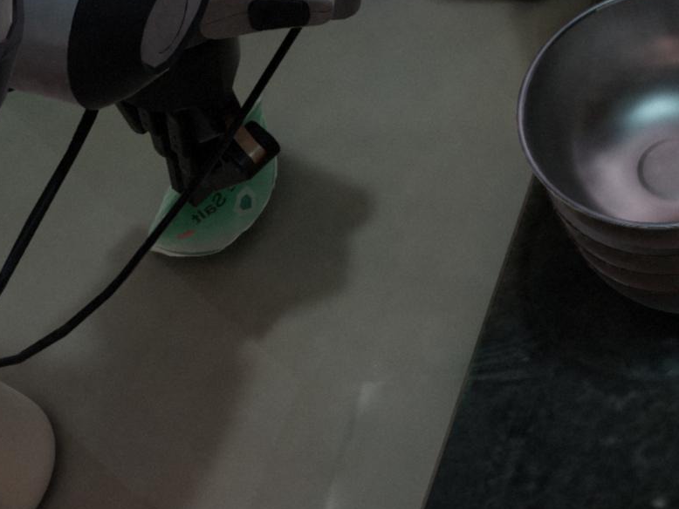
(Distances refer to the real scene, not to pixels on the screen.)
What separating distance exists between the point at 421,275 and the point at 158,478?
0.20m

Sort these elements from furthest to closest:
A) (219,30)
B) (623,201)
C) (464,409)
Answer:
(464,409) → (623,201) → (219,30)

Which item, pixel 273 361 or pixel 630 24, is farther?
pixel 273 361

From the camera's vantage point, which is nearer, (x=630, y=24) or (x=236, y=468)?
(x=630, y=24)

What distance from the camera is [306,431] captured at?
98.9cm

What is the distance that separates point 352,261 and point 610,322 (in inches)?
7.35

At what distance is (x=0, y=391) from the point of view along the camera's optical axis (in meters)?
1.04

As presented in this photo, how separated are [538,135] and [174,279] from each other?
33.0cm

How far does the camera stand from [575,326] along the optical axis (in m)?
0.94

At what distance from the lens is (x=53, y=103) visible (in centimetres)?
125.5

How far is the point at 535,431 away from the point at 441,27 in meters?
0.32

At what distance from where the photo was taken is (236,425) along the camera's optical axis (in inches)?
39.97

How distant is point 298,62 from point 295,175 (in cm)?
9.9

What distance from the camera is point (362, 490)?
0.95 meters

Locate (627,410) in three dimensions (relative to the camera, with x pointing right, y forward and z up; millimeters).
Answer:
(157, 895, -85)

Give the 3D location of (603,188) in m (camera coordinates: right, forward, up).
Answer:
(0.140, 0.875, 0.035)

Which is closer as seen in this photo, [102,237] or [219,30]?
[219,30]

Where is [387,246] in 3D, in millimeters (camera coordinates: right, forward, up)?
(30, 1035, 5)

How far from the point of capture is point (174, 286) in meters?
1.10

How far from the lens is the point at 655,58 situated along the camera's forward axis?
89.2 cm

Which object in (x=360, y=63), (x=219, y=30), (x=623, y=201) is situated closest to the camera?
(x=219, y=30)

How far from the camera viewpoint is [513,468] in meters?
0.91

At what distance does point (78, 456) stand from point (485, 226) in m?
0.30
